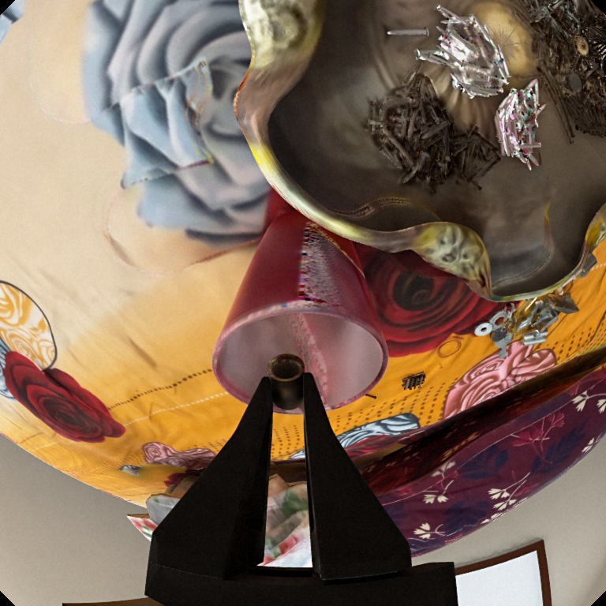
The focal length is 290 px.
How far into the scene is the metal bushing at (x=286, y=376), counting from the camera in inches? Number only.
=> 4.9
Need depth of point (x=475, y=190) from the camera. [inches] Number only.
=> 6.2
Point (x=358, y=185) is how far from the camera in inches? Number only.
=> 5.7
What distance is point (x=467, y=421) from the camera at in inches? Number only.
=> 16.3
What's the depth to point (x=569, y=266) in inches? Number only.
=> 5.7
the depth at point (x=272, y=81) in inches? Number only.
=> 3.1
